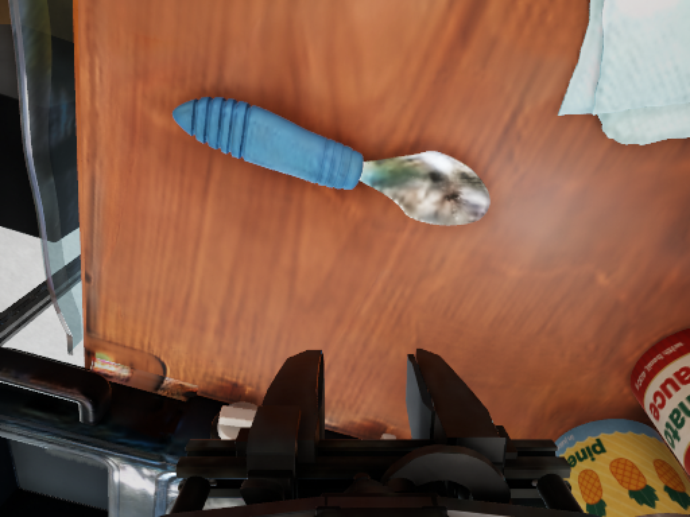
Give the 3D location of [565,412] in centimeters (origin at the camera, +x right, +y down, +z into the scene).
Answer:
(13.0, 9.1, 23.8)

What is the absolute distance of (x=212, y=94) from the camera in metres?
0.166

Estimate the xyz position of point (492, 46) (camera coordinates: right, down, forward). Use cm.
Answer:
(5.5, -7.9, 14.9)

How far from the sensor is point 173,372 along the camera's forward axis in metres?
0.250

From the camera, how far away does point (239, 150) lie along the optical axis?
0.538 feet

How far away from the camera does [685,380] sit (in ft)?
0.612

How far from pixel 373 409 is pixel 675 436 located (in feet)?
0.492

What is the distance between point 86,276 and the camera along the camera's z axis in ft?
0.718

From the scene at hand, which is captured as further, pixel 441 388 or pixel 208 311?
pixel 208 311

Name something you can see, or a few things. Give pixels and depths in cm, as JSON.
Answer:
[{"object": "blue handled spoon", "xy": [233, 124], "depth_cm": 16.1}]

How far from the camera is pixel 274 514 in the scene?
0.084m

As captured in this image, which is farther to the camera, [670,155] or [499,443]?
[670,155]

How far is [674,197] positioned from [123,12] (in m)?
0.235

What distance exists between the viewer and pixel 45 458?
288 mm

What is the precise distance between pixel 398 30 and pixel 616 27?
7.5 cm

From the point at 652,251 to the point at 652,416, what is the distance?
0.286 feet

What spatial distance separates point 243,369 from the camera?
0.799 ft
